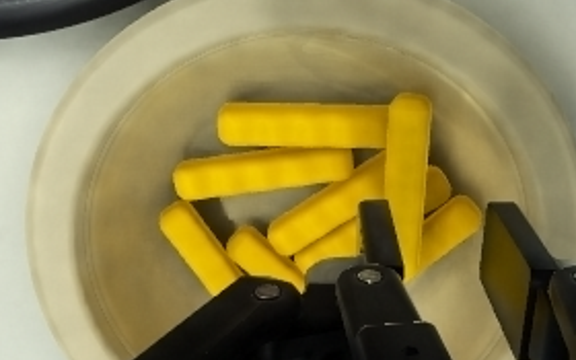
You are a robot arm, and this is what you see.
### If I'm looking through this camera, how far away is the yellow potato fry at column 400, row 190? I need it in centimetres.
About 19.8 centimetres.

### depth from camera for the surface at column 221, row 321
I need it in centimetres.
Roughly 11.2 centimetres from the viewpoint.

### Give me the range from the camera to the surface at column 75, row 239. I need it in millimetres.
About 197 millimetres from the camera.

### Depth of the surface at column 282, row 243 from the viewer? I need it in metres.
Close to 0.222 metres.

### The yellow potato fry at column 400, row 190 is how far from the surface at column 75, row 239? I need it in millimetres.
About 92 millimetres, straight-line.

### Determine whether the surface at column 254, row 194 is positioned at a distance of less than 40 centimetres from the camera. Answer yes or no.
Yes

